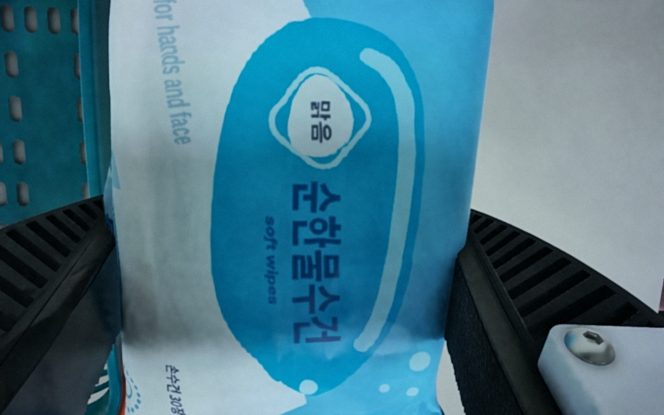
### Work out how far pixel (84, 23) is from the camera's viewpoint. Measure in cm. Just the number.
17.1

### Camera distance of pixel (469, 210)? Measure in cm. Just the number.
10.3

### Tell me how far into the scene pixel (595, 212) sits, measured from the camera. Measure in cm. Just the number.
28.1

### Pixel (121, 61) is how far from pixel (558, 292)? Measure in cm. Just the number.
10.3

### Tell me the distance from the viewpoint to pixel (448, 124). Measure in cm. Just the number.
9.3

### Find the distance between pixel (633, 198) and the camera. Measure in cm. Just the number.
28.2

### what is distance of pixel (558, 292) to the camera
Measure in cm. Just the number.
9.4

### the depth at pixel (121, 61)? Measure in cm. Just the number.
8.0

